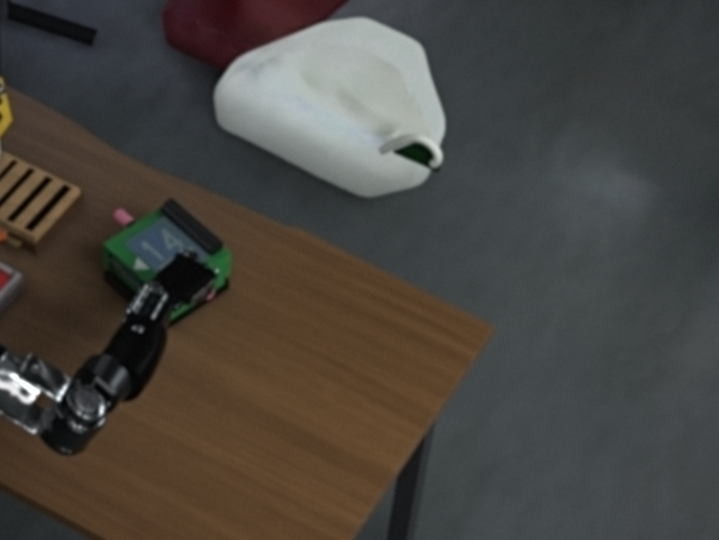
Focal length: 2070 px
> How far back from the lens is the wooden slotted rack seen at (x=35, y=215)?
It's 3.41 m away.
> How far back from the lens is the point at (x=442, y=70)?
It's 4.84 m away.
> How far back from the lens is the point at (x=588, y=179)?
It's 4.65 m away.
